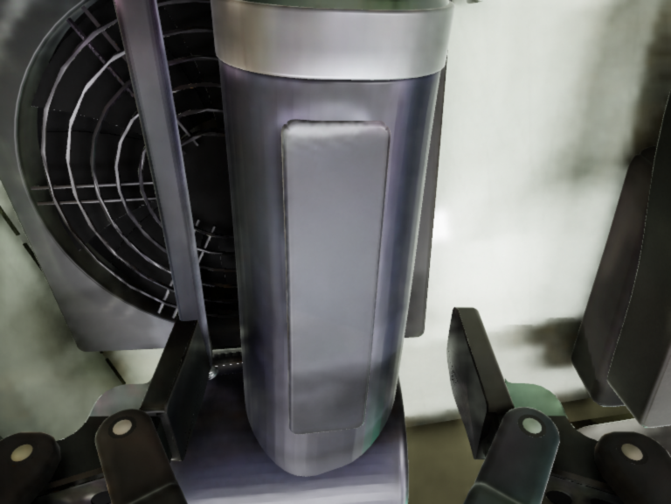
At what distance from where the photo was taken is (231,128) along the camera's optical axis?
100 mm

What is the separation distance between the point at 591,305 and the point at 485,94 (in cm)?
9.1

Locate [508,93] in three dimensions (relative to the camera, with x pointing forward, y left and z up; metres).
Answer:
(0.141, -0.049, 0.045)

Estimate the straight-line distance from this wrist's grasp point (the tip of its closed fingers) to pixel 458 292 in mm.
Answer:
54

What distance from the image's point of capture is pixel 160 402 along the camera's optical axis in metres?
0.11

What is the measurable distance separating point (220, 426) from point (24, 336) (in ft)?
0.23

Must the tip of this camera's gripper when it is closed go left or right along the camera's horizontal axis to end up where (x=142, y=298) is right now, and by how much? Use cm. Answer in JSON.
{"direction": "left", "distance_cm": 6.5}

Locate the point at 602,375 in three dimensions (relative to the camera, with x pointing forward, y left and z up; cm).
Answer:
(17.6, -9.5, -4.4)

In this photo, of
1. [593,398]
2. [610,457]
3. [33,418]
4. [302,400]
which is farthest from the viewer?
[593,398]

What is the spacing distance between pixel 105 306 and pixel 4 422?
4.3 cm

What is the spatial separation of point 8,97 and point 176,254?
6.0 centimetres

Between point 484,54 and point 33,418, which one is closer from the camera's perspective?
point 484,54

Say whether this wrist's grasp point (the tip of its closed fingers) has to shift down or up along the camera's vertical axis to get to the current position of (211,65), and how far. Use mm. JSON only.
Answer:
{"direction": "up", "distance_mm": 68}

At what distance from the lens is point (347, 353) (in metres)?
0.12

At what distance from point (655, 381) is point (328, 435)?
0.10 metres

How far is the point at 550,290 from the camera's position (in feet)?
0.60

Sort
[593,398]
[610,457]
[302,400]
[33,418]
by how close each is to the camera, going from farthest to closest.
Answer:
[593,398]
[33,418]
[302,400]
[610,457]

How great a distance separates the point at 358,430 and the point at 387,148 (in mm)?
84

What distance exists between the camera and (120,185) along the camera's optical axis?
0.14m

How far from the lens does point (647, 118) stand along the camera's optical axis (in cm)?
14.6

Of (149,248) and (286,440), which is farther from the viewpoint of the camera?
(149,248)

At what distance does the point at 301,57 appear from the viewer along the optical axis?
8.3 centimetres

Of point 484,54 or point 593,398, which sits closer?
point 484,54

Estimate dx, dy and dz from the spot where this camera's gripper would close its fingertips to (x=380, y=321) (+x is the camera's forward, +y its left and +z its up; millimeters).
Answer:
(-39, -13, 3)

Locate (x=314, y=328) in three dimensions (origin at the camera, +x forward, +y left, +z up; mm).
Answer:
(115, 5, -18)

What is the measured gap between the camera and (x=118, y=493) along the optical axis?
0.308 feet

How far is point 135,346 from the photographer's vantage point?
0.18 meters
